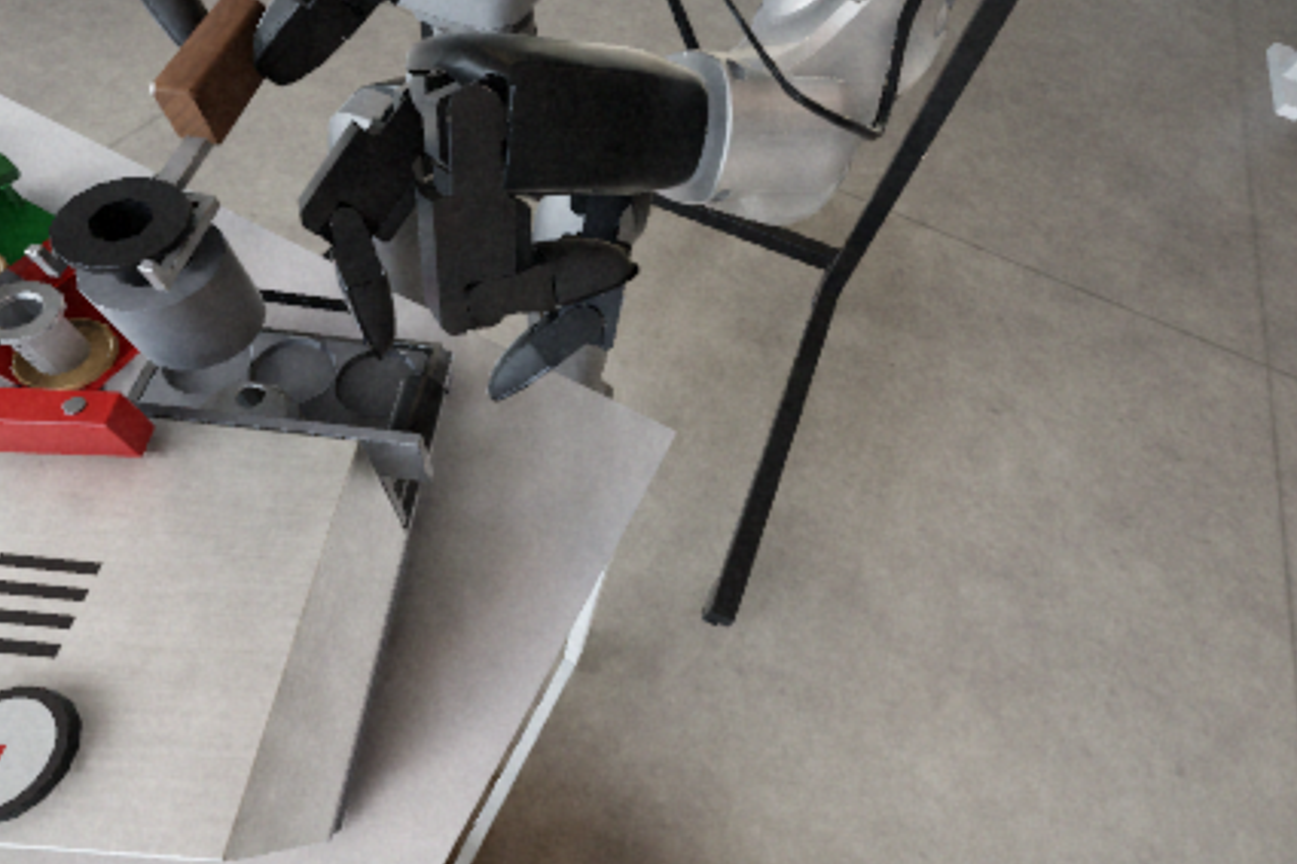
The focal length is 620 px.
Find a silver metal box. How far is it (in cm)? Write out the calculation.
Pixel: (190, 618)
Endpoints: (23, 848), (57, 387)
Apparent size = √((57 − 23)² + (848 − 387)²) = 462 px
Physical size ≈ 12.5 cm
Depth = focal length × physical size ÷ apparent size = 620 × 12.5 ÷ 462 = 16.8 cm
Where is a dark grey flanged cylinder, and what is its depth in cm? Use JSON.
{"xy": [157, 322], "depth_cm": 20.7}
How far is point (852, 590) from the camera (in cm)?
111.5
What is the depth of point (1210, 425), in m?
1.408
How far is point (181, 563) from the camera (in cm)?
19.3
